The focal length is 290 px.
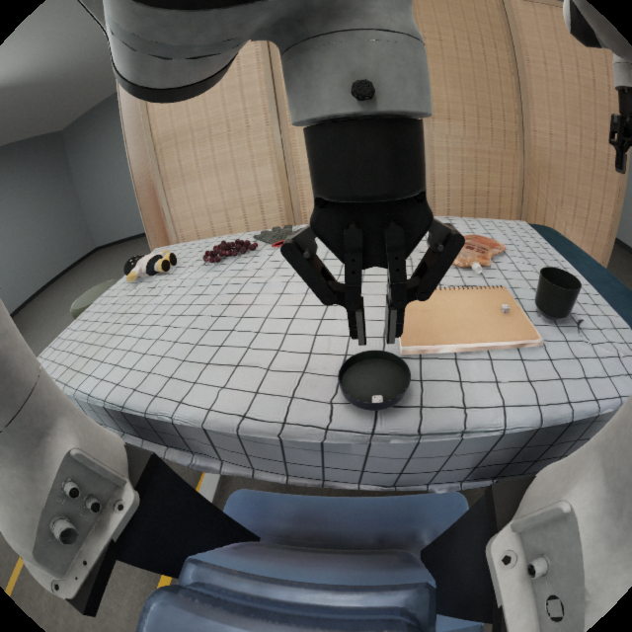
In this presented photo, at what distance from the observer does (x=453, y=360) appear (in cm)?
32.5

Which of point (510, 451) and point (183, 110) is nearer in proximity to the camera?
point (510, 451)

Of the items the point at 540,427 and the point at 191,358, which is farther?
the point at 191,358

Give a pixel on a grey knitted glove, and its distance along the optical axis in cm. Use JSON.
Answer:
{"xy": [268, 237], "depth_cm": 77.2}

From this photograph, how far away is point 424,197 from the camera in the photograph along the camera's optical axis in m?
0.17

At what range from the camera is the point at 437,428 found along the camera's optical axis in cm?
25.4

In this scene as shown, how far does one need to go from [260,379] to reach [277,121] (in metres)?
0.81

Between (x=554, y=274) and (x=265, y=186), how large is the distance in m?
0.86

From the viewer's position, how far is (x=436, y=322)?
0.38m

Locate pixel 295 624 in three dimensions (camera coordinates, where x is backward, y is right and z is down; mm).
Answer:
(-112, -14, 210)

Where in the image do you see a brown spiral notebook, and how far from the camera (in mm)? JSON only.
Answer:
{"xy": [475, 309], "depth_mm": 386}

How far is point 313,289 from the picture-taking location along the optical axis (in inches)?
8.32

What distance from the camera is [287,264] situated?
627mm

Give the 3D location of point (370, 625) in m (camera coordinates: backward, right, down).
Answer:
(-0.109, 0.037, 0.209)

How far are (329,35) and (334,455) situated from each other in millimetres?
340

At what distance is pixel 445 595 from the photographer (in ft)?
0.74

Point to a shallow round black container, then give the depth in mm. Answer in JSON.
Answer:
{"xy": [359, 383], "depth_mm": 315}

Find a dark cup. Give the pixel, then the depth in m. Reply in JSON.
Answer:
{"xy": [556, 288], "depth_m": 0.310}

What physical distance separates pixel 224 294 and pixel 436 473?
480 millimetres

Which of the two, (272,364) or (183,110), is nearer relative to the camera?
(272,364)

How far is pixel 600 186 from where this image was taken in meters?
0.67
